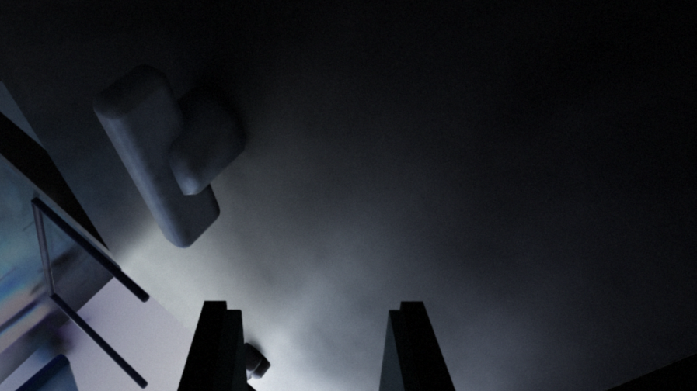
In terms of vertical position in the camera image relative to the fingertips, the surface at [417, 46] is further up.
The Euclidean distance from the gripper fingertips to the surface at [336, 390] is 9 in.
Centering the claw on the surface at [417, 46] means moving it 1 in right and 2 in up.
